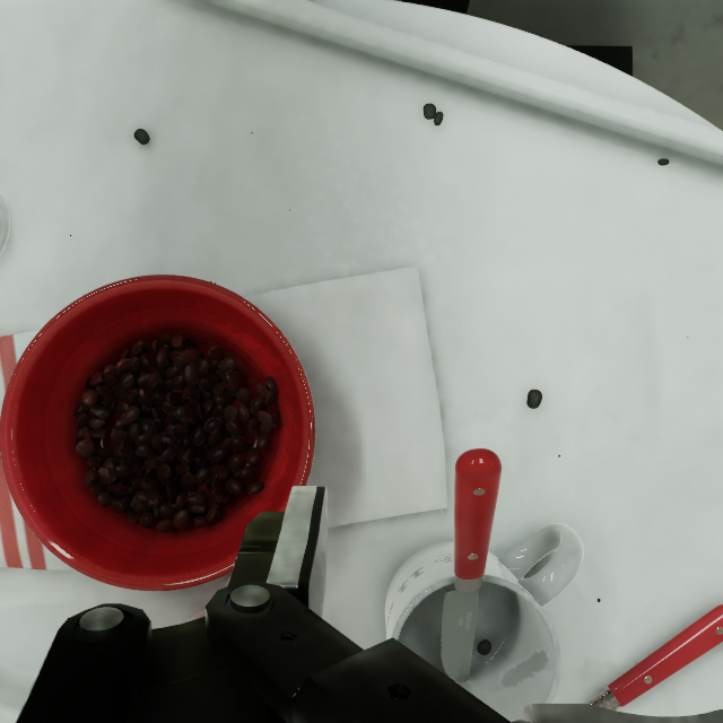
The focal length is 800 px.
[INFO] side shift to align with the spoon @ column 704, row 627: right by 15.2 cm
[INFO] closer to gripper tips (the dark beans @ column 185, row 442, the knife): the knife
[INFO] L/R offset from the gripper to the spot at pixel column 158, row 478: left by 16.2 cm
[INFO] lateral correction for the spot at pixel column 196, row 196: left
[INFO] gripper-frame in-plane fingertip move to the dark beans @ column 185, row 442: left by 14.3 cm; down by 9.0 cm
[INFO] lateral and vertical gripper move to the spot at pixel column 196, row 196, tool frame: left by 14.5 cm; up by 4.2 cm
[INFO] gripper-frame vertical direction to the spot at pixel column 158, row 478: down
